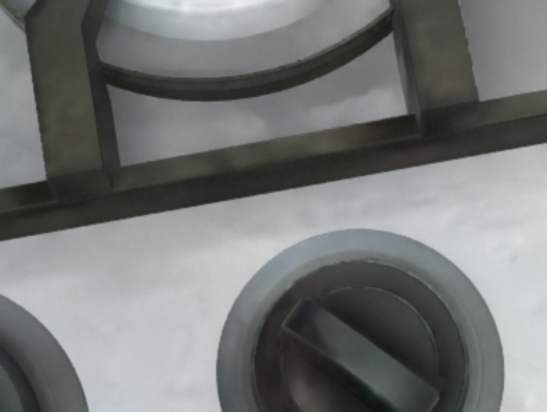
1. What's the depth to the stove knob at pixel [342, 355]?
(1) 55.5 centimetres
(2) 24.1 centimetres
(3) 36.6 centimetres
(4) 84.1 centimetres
2
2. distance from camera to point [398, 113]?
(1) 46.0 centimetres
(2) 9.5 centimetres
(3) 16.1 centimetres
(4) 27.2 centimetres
4
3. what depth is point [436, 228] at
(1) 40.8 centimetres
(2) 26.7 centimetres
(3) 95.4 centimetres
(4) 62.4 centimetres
2
